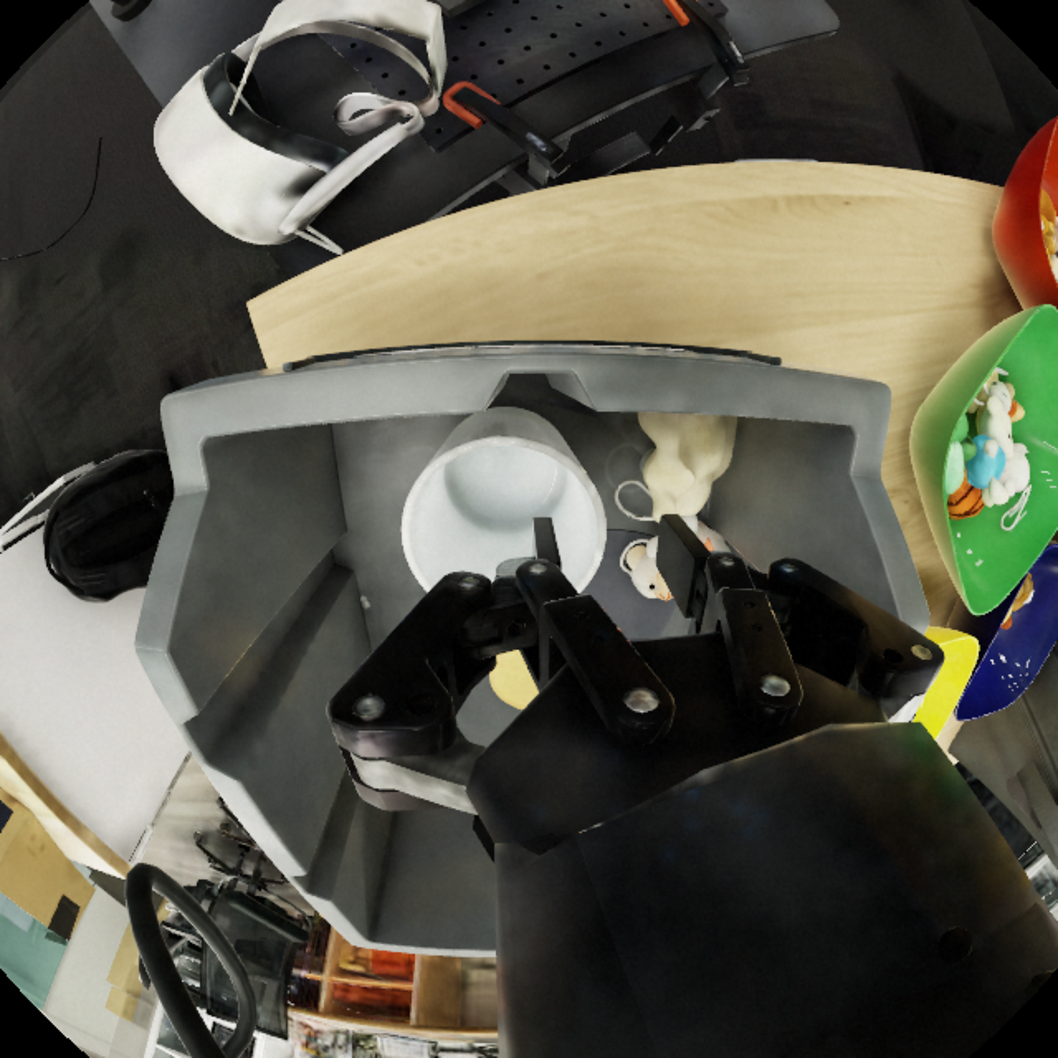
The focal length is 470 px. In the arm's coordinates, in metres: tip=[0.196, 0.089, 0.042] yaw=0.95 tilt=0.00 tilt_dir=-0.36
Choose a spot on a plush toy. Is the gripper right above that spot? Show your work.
Plush toy: at (997, 452)
Going straight down, the gripper lands at: (601, 533)
Offset right in the image ≈ 0.299 m
Offset up in the image ≈ 0.036 m
Image right, in the arm's axes = (cos(yaw), sin(yaw)) = (cos(0.95), sin(0.95)) = (0.582, 0.813)
Image up, in the arm's axes = (-sin(yaw), cos(yaw)) = (-0.813, 0.582)
Move = offset right × image right + offset up × image up = 0.299 × (0.582, 0.813) + 0.036 × (-0.813, 0.582) = (0.145, 0.264) m
New position = tip + move = (0.196, 0.089) + (0.145, 0.264) = (0.341, 0.353) m
Length of the move = √(0.145² + 0.264²) = 0.301 m
Lined up (within 0.02 m)? 0.301 ≥ 0.02, so no
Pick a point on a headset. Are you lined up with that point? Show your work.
Headset: at (202, 156)
Going straight down, the gripper lands at: (601, 533)
Offset right in the image ≈ -0.243 m
Offset up in the image ≈ 0.228 m
Image right, in the arm's axes = (cos(yaw), sin(yaw)) = (cos(0.95), sin(0.95)) = (0.582, 0.813)
Image up, in the arm's axes = (-sin(yaw), cos(yaw)) = (-0.813, 0.582)
Move = offset right × image right + offset up × image up = -0.243 × (0.582, 0.813) + 0.228 × (-0.813, 0.582) = (-0.327, -0.065) m
New position = tip + move = (0.196, 0.089) + (-0.327, -0.065) = (-0.131, 0.024) m
Length of the move = √((-0.327)² + (-0.065)²) = 0.333 m
Lined up (within 0.02 m)? 0.333 ≥ 0.02, so no
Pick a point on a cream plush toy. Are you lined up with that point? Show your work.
Cream plush toy: at (693, 463)
Going straight down, the gripper lands at: (601, 533)
Offset right in the image ≈ 0.058 m
Offset up in the image ≈ 0.011 m
Image right, in the arm's axes = (cos(yaw), sin(yaw)) = (cos(0.95), sin(0.95)) = (0.582, 0.813)
Image up, in the arm's axes = (-sin(yaw), cos(yaw)) = (-0.813, 0.582)
Move = offset right × image right + offset up × image up = 0.058 × (0.582, 0.813) + 0.011 × (-0.813, 0.582) = (0.025, 0.054) m
New position = tip + move = (0.196, 0.089) + (0.025, 0.054) = (0.221, 0.143) m
Length of the move = √(0.025² + 0.054²) = 0.060 m
Lined up (within 0.02 m)? 0.060 ≥ 0.02, so no
